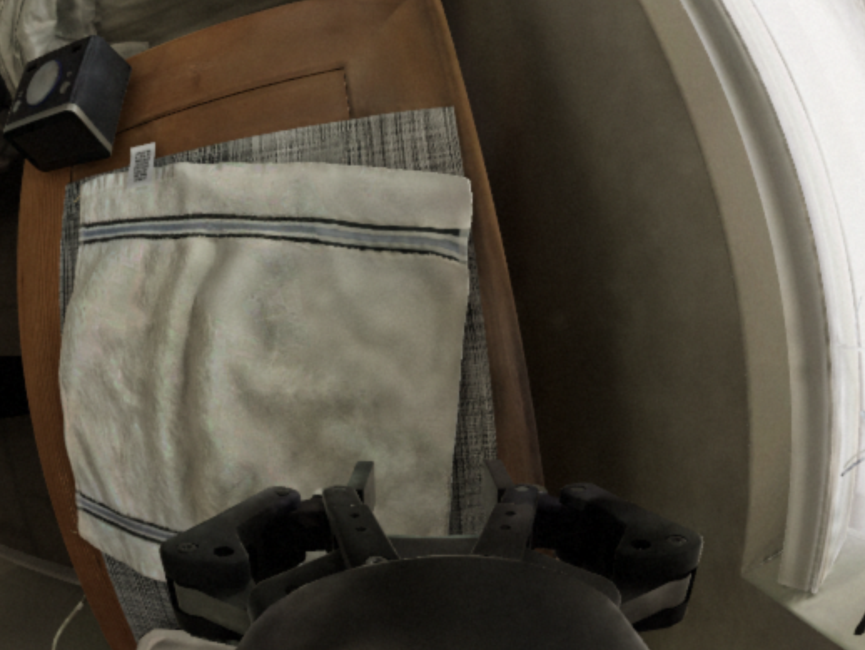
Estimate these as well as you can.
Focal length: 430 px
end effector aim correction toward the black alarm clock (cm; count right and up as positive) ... -27.8, +21.0
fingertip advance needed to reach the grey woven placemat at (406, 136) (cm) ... 7.5
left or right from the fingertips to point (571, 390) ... right
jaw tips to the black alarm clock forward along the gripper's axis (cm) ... 1.6
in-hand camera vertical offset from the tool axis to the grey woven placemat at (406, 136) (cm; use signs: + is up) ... +19.4
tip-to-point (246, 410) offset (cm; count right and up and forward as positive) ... -11.3, +1.5, +6.7
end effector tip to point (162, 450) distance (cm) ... 19.6
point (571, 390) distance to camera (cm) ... 40.3
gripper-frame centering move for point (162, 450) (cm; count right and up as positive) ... -18.2, -2.2
